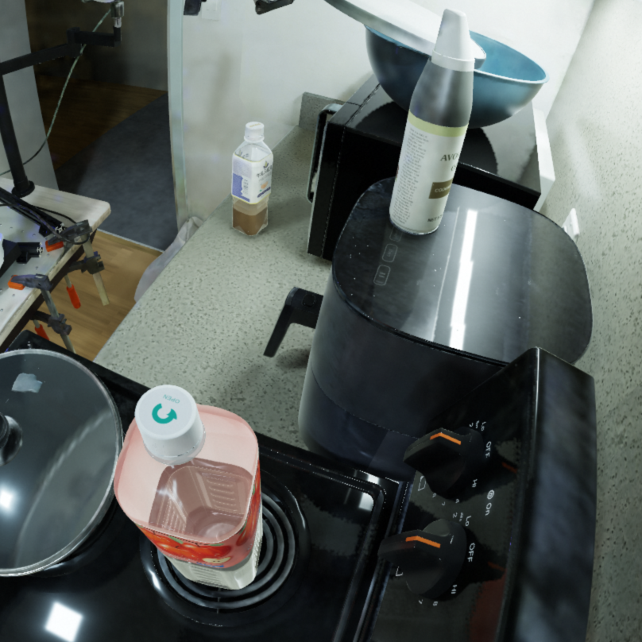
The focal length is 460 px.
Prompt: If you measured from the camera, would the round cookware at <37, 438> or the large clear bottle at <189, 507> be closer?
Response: large clear bottle

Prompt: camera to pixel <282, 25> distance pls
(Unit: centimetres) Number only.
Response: 98.0

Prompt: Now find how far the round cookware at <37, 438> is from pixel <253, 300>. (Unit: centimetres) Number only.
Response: 42.0

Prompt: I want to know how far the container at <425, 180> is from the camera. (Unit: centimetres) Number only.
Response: 39.3

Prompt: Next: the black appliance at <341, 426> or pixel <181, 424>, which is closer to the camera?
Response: pixel <181, 424>

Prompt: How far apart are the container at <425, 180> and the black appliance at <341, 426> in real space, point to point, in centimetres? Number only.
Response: 26.6

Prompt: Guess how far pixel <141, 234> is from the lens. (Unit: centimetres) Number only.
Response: 207.0

